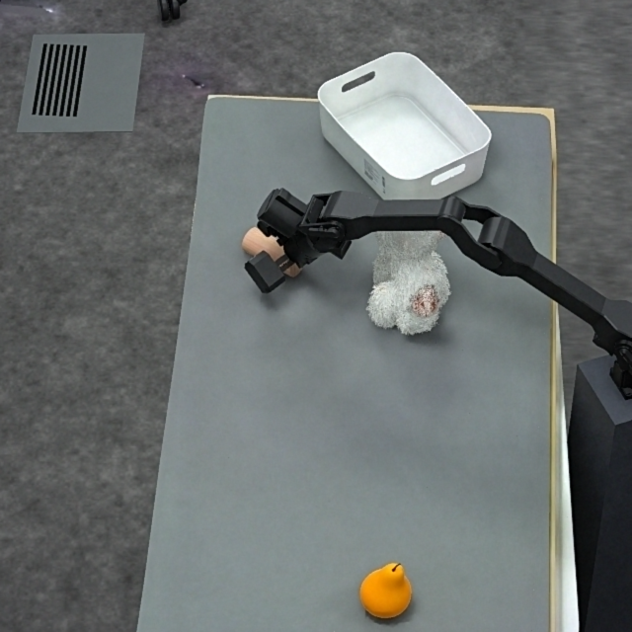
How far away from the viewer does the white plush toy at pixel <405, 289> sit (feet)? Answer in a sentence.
It's about 13.6 feet away.
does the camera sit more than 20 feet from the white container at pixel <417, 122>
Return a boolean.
false
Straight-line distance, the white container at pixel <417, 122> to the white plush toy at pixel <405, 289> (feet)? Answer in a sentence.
It comes to 1.6 feet.
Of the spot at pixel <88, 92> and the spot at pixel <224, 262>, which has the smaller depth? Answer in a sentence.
The closer one is the spot at pixel <224, 262>.
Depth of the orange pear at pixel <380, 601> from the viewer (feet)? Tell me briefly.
Around 12.3 feet.
